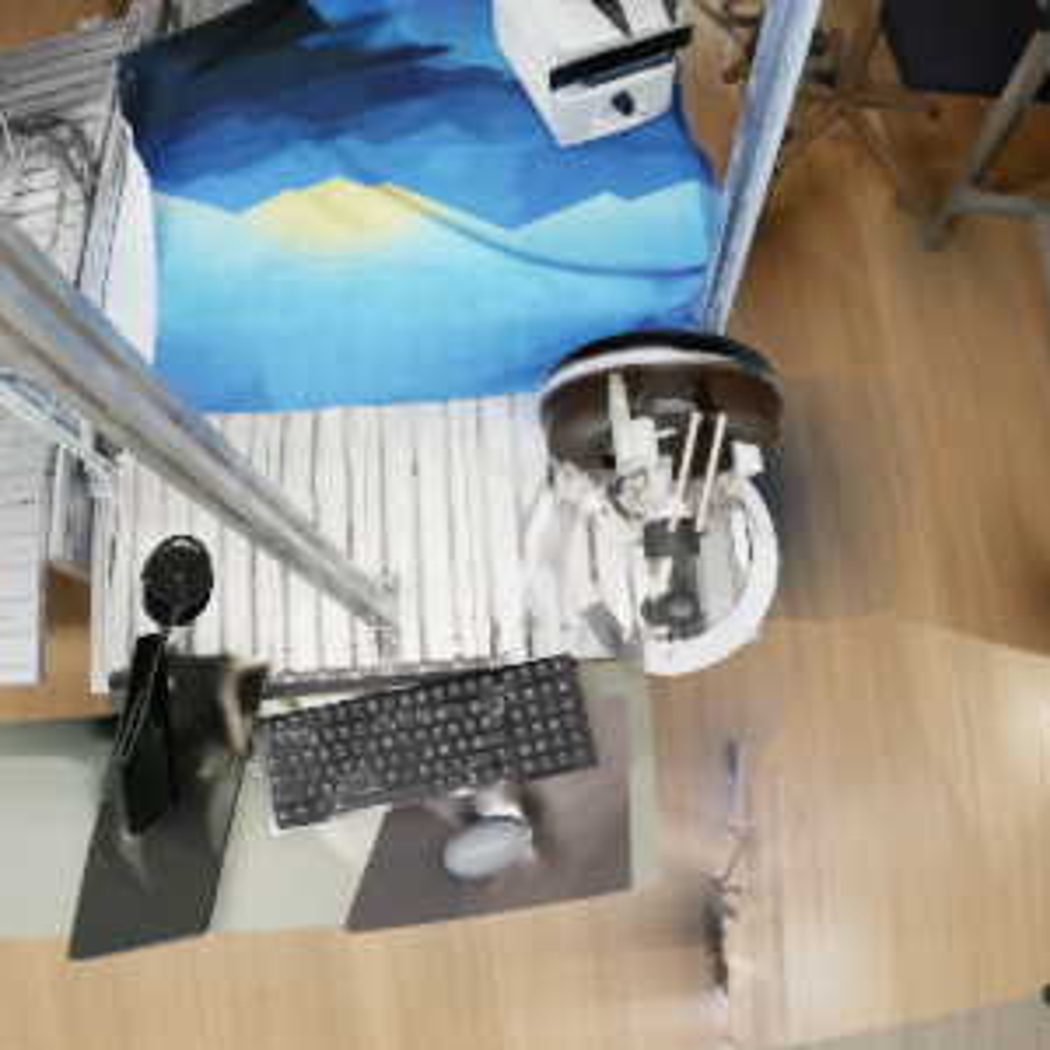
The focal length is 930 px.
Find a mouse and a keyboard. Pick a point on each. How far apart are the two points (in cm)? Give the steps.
Mouse: pixel (495, 841), depth ≈ 95.9 cm
Keyboard: pixel (320, 782), depth ≈ 98.9 cm
Gap across the image ≈ 20.9 cm
Depth gap = 98.9 - 95.9 = 3.0 cm
Total distance = √(gap across the image² + depth gap²) = √(20.9² + 3.0²) = 21.1 cm
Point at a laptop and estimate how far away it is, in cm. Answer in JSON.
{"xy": [169, 859], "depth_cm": 94.3}
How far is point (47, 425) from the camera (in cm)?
91.5
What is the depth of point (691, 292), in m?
1.141
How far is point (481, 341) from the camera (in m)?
1.118
